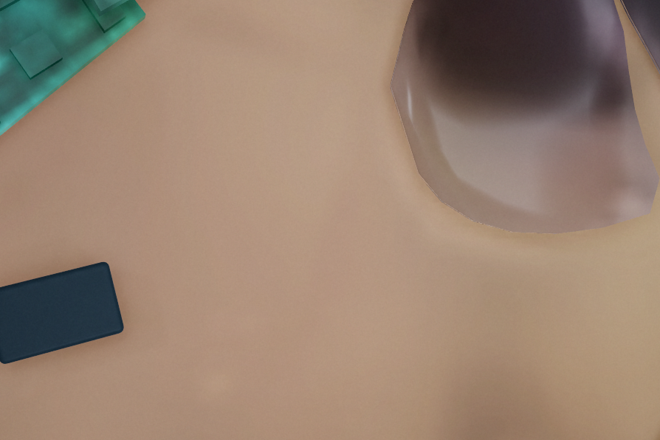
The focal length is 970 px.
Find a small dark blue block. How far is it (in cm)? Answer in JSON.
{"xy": [70, 300], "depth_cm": 15.6}
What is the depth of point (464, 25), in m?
0.183
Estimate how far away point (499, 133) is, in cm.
17.7
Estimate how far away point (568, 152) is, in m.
0.176
